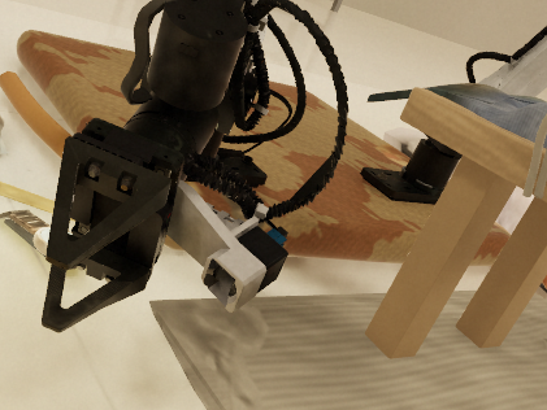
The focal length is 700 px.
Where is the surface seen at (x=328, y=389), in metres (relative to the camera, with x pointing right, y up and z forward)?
(0.046, -0.158, 0.601)

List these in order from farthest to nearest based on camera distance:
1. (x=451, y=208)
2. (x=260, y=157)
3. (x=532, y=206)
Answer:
(x=260, y=157) > (x=532, y=206) > (x=451, y=208)

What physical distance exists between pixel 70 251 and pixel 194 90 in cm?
14.9

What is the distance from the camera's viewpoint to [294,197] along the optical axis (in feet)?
1.546

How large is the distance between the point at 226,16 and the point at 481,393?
0.457m

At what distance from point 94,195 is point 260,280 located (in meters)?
0.119

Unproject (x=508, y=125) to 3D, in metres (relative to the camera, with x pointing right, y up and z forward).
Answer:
(0.191, 0.065, 0.587)

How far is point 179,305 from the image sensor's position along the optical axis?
2.071 feet

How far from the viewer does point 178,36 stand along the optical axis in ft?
1.446

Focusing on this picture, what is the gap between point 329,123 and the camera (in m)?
1.222

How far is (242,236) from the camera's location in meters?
0.443

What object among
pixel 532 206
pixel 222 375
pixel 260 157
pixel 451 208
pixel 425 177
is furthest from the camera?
pixel 425 177

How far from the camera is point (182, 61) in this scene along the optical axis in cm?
45.1

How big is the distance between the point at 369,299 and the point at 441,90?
0.862ft

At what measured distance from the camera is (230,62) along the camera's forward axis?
1.519 ft

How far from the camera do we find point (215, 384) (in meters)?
0.544

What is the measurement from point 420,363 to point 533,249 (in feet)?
0.571

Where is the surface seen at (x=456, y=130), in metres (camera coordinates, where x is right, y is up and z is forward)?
(0.153, 0.063, 0.603)

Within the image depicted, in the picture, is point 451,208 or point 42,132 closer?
point 451,208

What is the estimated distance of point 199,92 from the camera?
0.468 meters

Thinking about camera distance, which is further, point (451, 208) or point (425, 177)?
point (425, 177)

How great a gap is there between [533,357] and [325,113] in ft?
1.981

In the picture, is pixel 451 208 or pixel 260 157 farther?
pixel 260 157
